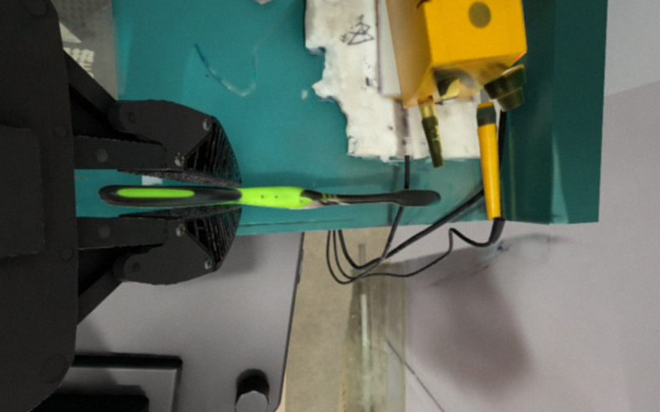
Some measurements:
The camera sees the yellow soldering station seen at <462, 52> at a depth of 18.1 centimetres.
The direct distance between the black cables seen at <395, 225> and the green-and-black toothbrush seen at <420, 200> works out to 3.1 centimetres.
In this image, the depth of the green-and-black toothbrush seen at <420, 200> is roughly 20.4 centimetres.
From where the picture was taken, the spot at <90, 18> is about 20.3 centimetres away.
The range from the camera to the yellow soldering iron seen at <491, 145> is 22.5 centimetres.
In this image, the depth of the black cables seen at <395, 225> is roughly 22.8 centimetres.
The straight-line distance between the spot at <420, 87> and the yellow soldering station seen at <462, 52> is 2.7 centimetres.
